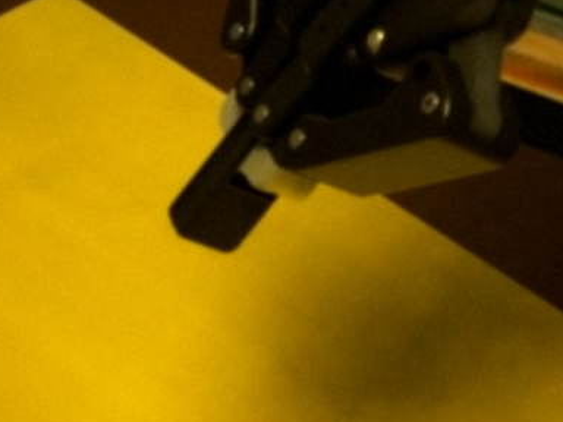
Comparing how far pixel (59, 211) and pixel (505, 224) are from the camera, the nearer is pixel (59, 211).
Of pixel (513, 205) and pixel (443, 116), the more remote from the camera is pixel (513, 205).
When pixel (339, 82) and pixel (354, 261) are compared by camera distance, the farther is pixel (354, 261).
